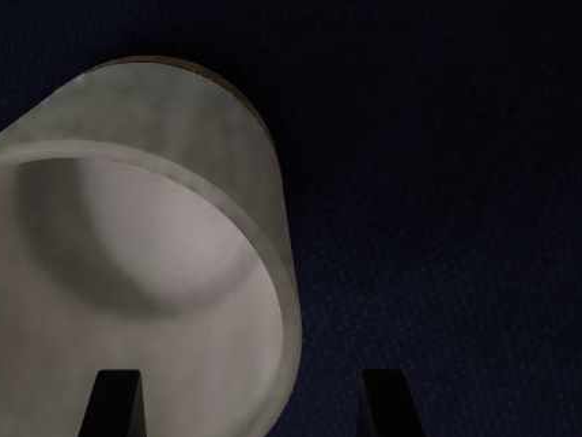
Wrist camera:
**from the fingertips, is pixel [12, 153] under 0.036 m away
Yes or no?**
No

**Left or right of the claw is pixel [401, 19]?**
Right

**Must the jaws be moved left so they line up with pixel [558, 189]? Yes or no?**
No

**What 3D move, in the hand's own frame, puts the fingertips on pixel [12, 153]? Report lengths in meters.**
Left 0.043 m, up 0.042 m, forward 0.018 m

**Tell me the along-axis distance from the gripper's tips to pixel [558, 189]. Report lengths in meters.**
0.131 m

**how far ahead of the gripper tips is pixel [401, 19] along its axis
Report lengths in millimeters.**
133 mm

